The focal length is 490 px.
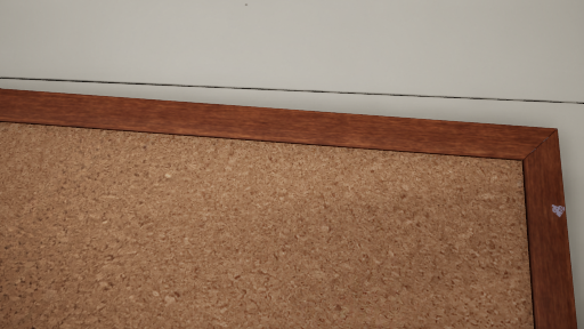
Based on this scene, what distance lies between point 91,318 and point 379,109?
0.575 feet

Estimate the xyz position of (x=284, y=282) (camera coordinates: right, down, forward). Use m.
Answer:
(-0.003, 0.054, 0.225)

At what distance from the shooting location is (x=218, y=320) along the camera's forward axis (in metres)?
0.220

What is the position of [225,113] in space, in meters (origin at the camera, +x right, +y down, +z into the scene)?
(-0.034, -0.026, 0.250)

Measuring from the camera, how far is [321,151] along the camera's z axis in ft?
0.806

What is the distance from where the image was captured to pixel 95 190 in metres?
0.241

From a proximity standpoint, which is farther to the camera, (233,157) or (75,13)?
(75,13)

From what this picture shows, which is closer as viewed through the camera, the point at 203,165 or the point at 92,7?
the point at 203,165

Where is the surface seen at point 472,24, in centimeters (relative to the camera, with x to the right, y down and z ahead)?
(10.4, -8.1, 28.5)

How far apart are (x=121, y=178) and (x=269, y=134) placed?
0.076 metres

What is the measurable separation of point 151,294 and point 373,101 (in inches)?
5.92

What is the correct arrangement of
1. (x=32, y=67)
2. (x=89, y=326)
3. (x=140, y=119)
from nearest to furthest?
(x=89, y=326)
(x=140, y=119)
(x=32, y=67)

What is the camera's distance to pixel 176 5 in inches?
11.46

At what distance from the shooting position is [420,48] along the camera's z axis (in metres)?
0.280

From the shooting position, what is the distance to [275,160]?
24.5cm

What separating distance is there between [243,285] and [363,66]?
0.136 metres

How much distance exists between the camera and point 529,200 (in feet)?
0.770

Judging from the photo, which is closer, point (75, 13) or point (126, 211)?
point (126, 211)

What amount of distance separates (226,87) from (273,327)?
130 millimetres

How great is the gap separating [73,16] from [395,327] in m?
0.245

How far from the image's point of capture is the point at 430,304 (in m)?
0.221

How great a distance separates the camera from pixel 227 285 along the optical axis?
0.738ft

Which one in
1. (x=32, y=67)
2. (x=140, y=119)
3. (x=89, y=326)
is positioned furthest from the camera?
(x=32, y=67)
